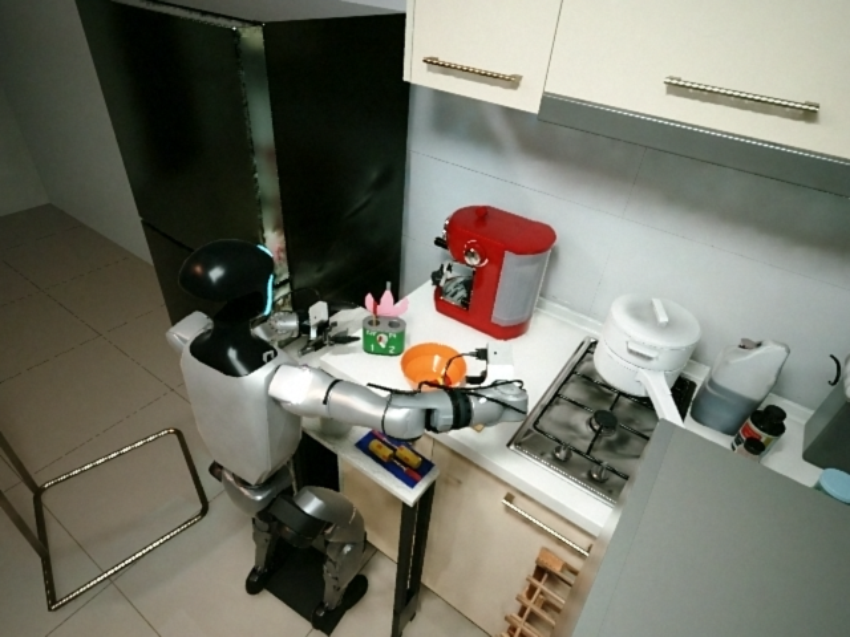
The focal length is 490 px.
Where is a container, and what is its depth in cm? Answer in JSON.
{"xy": [720, 390], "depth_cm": 106.4}
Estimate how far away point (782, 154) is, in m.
0.723
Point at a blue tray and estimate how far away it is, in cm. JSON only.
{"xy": [365, 442], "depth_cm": 112.3}
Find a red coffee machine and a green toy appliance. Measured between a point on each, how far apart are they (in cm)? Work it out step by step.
Red coffee machine: at (486, 244), depth: about 119.9 cm
Green toy appliance: at (385, 325), depth: about 120.7 cm
Difference in the image plane: about 31.6 cm
Depth difference = 120.7 - 119.9 = 0.8 cm
Total distance = sqrt(difference in the image plane^2 + depth difference^2) = sqrt(31.6^2 + 0.8^2) = 31.6 cm
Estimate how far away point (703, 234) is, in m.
1.118
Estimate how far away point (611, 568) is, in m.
0.521
